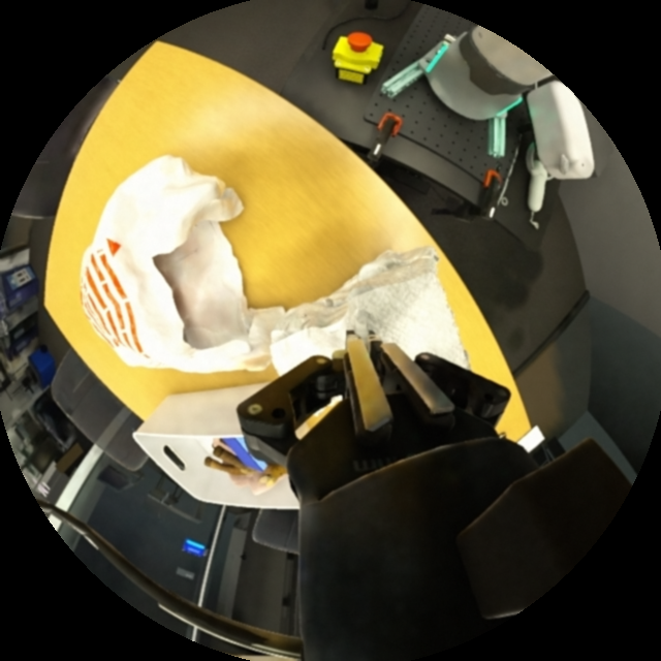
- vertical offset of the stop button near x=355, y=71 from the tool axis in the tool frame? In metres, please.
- Go 0.387 m up.
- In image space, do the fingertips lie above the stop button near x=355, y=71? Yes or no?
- No.
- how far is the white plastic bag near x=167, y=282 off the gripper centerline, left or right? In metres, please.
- Estimate: 0.323 m to the left.
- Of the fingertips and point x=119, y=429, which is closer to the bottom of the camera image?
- Point x=119, y=429 is closer to the bottom edge than the fingertips.
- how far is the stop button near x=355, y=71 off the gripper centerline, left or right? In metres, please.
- Estimate: 0.032 m to the right.
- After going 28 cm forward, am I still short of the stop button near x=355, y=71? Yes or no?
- No.
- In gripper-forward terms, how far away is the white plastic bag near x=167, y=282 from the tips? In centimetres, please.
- Roughly 24.0 cm.
